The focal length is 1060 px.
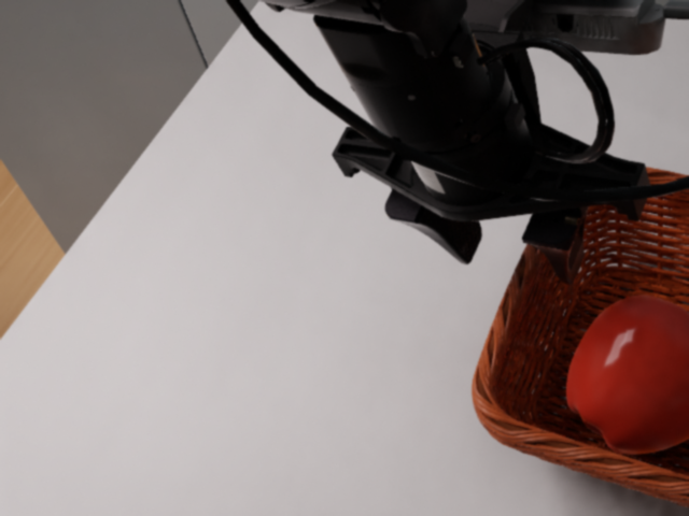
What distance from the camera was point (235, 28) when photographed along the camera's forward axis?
1081 millimetres

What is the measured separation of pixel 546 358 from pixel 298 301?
0.174m

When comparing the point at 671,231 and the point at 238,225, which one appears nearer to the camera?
the point at 671,231

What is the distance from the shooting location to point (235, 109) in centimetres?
83.5

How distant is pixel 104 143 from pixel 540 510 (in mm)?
890

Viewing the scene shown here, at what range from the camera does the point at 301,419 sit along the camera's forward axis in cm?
64.6

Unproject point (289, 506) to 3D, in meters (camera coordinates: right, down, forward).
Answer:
(-0.032, 0.144, 0.612)

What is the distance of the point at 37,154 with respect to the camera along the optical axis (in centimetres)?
139.1

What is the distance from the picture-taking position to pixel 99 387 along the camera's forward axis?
2.278 feet

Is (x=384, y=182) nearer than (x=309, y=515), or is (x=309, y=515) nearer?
(x=384, y=182)

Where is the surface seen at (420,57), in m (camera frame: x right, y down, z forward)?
(0.030, -0.080, 0.423)

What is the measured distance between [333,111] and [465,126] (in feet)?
0.287

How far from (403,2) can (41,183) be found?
114.5 cm

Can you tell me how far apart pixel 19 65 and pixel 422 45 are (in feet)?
3.081

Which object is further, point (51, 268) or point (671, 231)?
point (51, 268)

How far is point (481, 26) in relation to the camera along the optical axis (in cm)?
49.3

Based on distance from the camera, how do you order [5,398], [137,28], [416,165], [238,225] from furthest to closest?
[137,28]
[238,225]
[5,398]
[416,165]

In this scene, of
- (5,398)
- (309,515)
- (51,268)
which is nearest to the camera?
(309,515)

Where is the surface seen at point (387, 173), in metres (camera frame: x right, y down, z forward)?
(0.022, -0.043, 0.540)

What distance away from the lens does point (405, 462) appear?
61.4 centimetres

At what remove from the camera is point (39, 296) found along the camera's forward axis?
756mm

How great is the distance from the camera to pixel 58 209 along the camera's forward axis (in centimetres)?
149.0

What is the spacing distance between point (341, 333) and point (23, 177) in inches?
35.58
